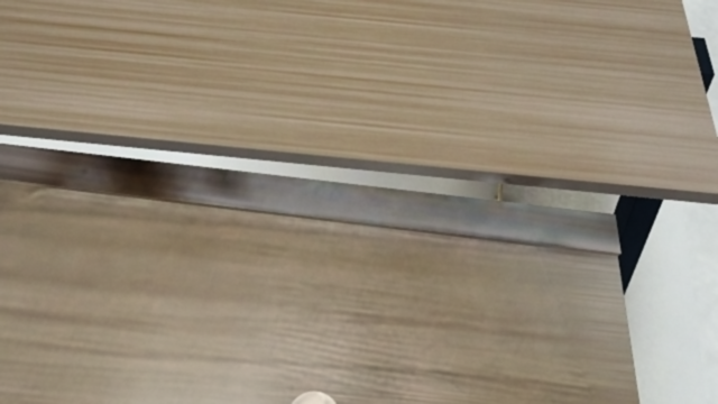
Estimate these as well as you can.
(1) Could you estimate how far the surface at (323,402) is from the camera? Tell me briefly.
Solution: Roughly 27.5 cm from the viewpoint.
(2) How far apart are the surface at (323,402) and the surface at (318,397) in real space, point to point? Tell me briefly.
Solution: That's roughly 0.4 cm.
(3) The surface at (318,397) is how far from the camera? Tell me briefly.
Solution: Around 27.6 cm.
